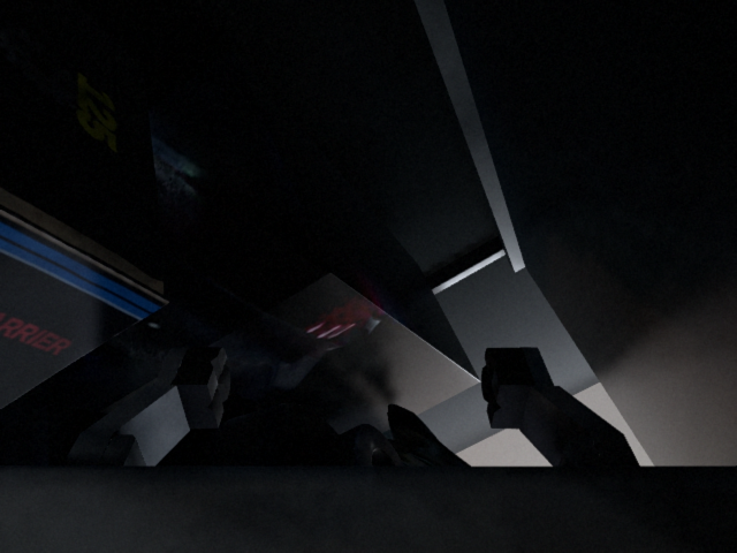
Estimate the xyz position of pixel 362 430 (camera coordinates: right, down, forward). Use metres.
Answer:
(-0.002, 0.059, 0.193)

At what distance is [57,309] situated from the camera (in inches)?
5.80

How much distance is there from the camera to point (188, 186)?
0.28m

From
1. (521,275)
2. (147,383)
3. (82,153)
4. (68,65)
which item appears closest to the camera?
(82,153)

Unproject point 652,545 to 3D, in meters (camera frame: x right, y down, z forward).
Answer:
(0.050, 0.048, 0.089)

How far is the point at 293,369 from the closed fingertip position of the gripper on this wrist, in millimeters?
169

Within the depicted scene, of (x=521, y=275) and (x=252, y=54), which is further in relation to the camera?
(x=521, y=275)

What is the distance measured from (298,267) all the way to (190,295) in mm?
63

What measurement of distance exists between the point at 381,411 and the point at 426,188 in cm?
27.2

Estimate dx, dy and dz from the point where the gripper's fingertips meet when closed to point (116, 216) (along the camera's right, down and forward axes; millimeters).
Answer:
(-75, -44, 3)

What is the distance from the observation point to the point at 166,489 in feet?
0.32

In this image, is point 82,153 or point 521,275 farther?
point 521,275

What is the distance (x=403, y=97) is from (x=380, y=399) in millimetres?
282

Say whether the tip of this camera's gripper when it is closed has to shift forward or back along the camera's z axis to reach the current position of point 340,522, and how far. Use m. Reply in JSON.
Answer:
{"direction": "back", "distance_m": 0.062}

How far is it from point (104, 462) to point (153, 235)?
0.267 feet

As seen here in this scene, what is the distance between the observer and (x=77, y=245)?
0.439 ft

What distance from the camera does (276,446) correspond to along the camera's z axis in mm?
183

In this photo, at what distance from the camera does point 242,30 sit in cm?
35.6

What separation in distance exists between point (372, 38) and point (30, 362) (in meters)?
0.35

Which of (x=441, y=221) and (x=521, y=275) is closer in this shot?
(x=441, y=221)

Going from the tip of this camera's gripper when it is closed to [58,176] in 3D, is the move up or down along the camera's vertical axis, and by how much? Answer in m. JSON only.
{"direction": "up", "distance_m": 0.054}

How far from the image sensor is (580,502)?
0.10m

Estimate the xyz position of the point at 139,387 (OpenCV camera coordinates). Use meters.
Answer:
(-0.115, 0.056, 0.253)

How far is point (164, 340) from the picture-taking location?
25.6 centimetres

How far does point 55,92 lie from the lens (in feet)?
0.54

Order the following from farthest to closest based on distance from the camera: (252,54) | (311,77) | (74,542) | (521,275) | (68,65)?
(521,275)
(311,77)
(252,54)
(68,65)
(74,542)

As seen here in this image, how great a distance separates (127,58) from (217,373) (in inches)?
6.60
